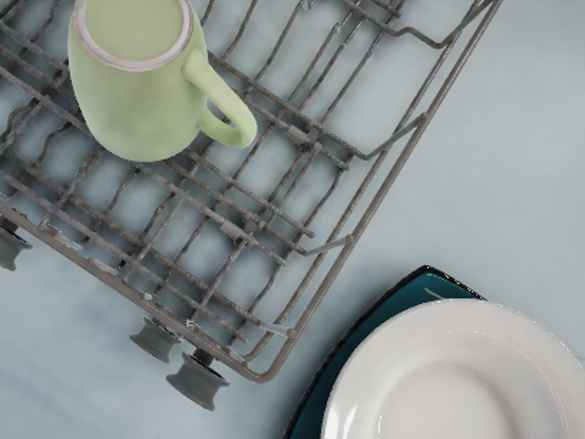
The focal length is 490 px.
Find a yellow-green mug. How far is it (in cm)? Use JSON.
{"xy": [126, 104], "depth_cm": 25.2}
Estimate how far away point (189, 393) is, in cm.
22.8
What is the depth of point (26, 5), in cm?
35.7
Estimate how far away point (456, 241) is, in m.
0.359
